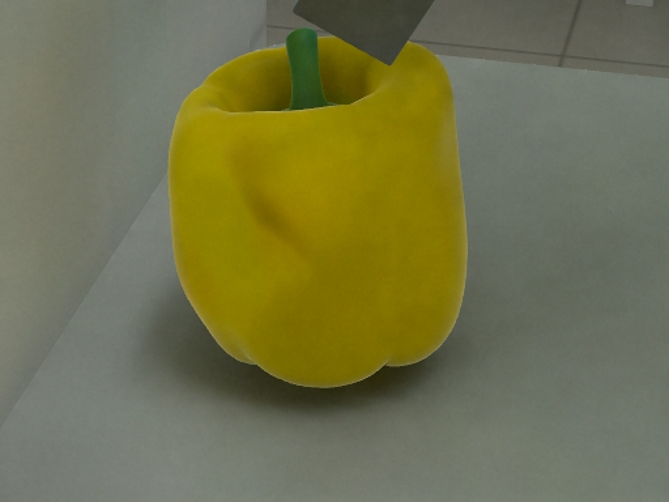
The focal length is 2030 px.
Depth estimate for the yellow pepper at (272, 245), please. Reply in plain English. Answer: About 45.7 cm.
what depth is the point at (254, 157) at
Reply in plain English. Answer: Maybe 45.1 cm.
The yellow pepper at (272, 245) is how far from the point at (352, 93)? Reply in plain English. Answer: I get 5.2 cm.
